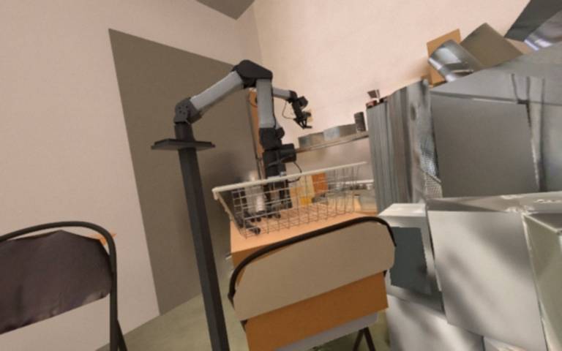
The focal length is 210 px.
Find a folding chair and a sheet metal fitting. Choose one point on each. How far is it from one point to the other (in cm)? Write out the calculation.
Folding chair: pixel (304, 273), depth: about 48.2 cm
Sheet metal fitting: pixel (530, 202), depth: about 50.6 cm
Offset across the image: about 56.4 cm
Depth offset = 50.6 - 48.2 = 2.4 cm
Distance = sqrt(offset across the image^2 + depth offset^2) = sqrt(56.4^2 + 2.4^2) = 56.5 cm
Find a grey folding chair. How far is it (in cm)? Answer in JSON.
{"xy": [82, 278], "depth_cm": 71.0}
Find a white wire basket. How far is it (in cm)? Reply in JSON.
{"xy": [295, 175], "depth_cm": 60.6}
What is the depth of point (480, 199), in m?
0.619
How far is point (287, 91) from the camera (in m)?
1.522
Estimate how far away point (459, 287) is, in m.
0.553
